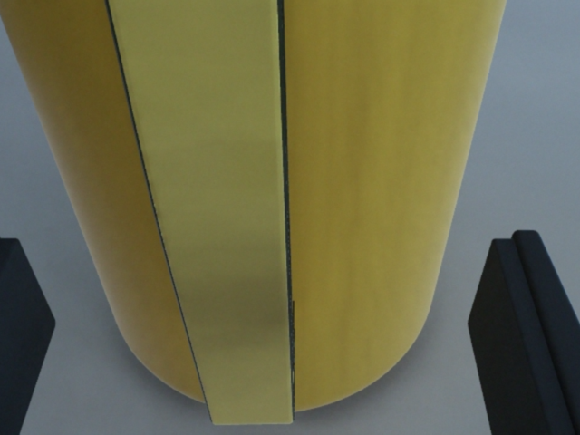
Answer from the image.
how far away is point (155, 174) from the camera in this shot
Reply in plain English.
3.5 inches.
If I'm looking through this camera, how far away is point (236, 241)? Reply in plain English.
It's about 3.9 inches away.
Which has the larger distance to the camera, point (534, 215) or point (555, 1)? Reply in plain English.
Point (555, 1) sits farther back.
